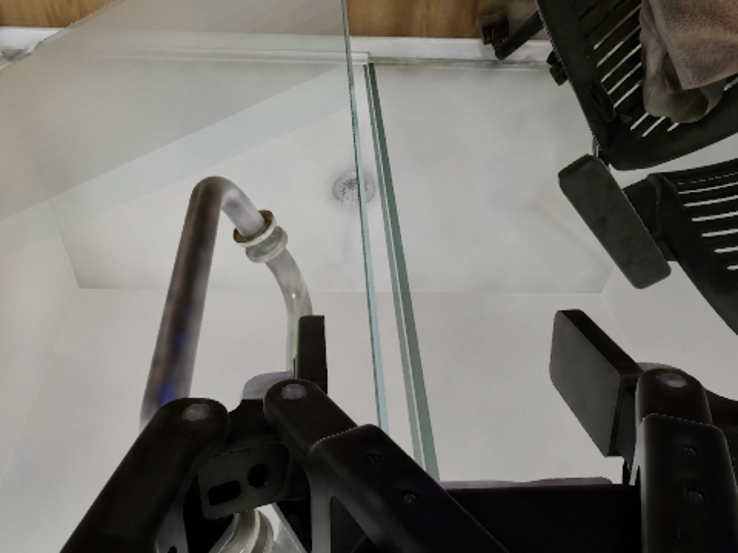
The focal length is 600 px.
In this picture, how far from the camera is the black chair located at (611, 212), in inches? 27.4 inches.
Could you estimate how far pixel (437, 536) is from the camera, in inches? 3.1 inches.
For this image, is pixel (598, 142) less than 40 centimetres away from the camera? No.
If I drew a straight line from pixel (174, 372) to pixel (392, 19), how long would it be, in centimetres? 115.2 centimetres.
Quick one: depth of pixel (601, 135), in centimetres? 89.2 centimetres.
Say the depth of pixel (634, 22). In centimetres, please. 80.8 centimetres.
